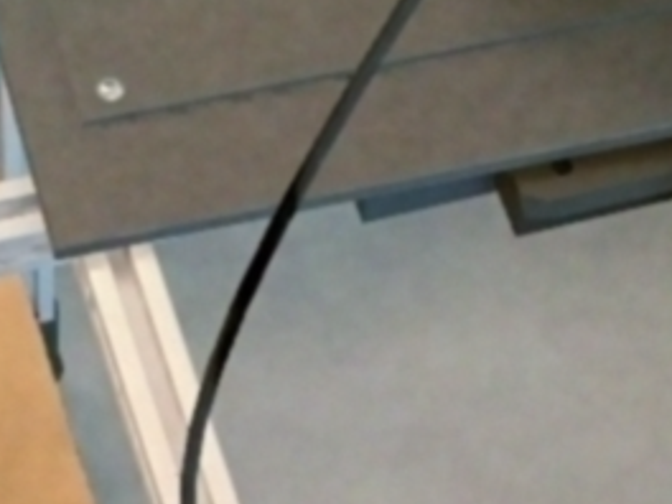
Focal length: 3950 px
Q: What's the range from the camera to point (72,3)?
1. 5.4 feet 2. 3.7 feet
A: 2. 3.7 feet
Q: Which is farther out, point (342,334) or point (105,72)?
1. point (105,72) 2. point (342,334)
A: 2. point (342,334)
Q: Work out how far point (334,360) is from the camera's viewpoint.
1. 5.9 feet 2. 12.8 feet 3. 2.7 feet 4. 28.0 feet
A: 1. 5.9 feet
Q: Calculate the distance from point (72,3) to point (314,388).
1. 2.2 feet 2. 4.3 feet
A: 1. 2.2 feet
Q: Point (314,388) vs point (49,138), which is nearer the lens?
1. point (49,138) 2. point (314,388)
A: 1. point (49,138)
